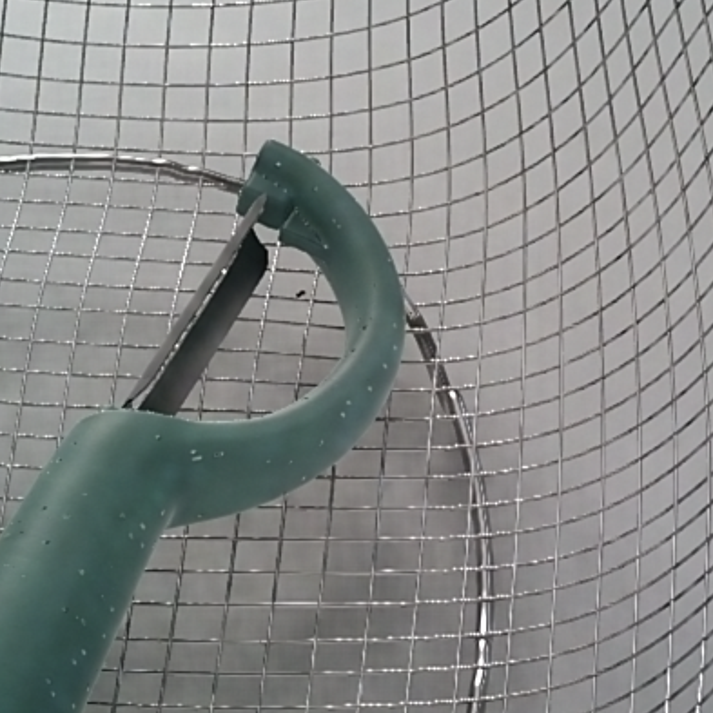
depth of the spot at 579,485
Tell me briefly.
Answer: Estimated at 58.5 cm.
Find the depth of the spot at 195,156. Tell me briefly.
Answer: The depth is 67.1 cm.
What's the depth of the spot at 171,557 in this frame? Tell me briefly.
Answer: About 59.9 cm.
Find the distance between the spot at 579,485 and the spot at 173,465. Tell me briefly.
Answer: roughly 5.6 cm
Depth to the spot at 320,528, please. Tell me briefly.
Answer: 60.4 cm.
